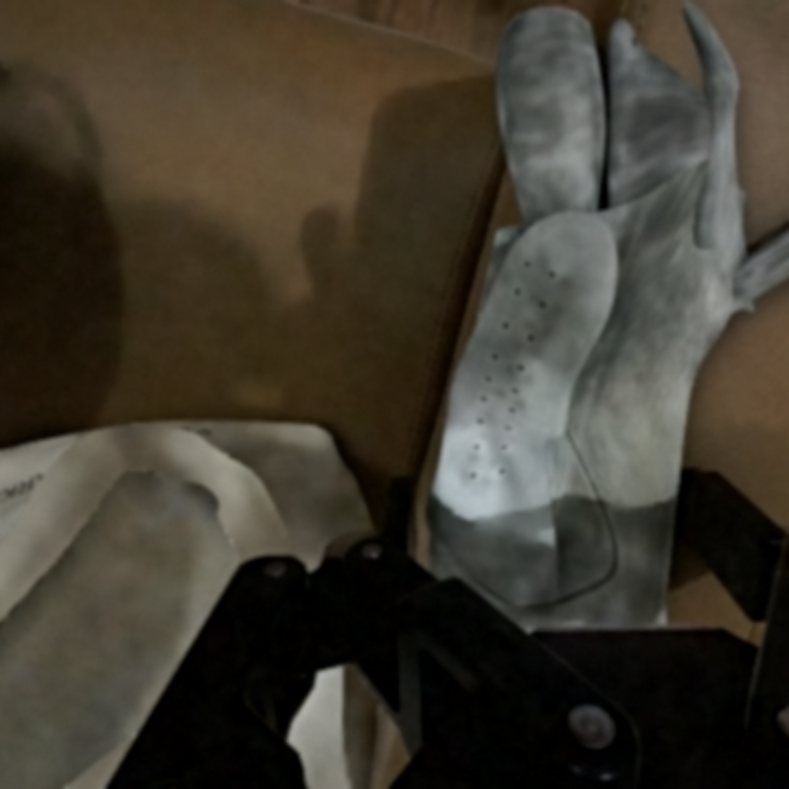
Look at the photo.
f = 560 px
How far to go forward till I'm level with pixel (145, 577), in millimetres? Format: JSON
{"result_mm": 80}
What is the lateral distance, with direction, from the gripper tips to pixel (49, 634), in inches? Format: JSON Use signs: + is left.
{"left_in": 7.5}
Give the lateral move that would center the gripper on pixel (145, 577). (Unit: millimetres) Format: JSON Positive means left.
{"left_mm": 174}
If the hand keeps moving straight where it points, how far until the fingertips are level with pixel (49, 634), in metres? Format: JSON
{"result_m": 0.036}
